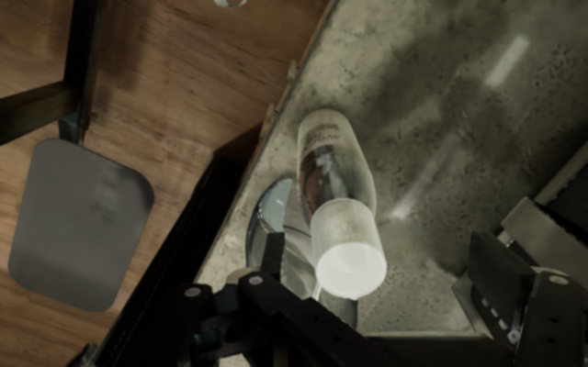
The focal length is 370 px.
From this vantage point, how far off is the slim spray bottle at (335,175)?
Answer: 8.4 in.
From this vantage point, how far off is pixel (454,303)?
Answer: 17.6 in.
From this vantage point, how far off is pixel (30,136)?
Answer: 50.5 in.
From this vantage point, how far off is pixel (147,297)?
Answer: 26.1 in.
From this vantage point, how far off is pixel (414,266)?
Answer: 16.7 in.
